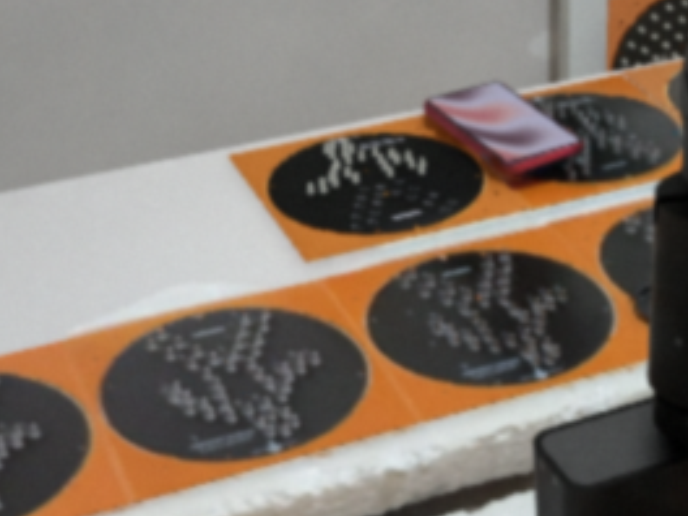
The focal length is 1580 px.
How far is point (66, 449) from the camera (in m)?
1.05
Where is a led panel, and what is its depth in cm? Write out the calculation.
Pixel: (246, 394)
Edge pixels: (100, 422), (370, 345)
Size in pixels = sqrt((370 - 100)**2 + (422 - 345)**2) = 281 px
True size ~ 20.0 cm
Depth = focal length * true size / size in pixels = 1580 * 20.0 / 281 = 112.5 cm
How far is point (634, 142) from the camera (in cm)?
143.4
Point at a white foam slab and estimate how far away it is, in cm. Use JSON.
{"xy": [50, 261], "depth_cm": 125.9}
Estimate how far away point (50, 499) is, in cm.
101.1
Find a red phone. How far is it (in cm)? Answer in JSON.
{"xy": [488, 126], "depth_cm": 141.5}
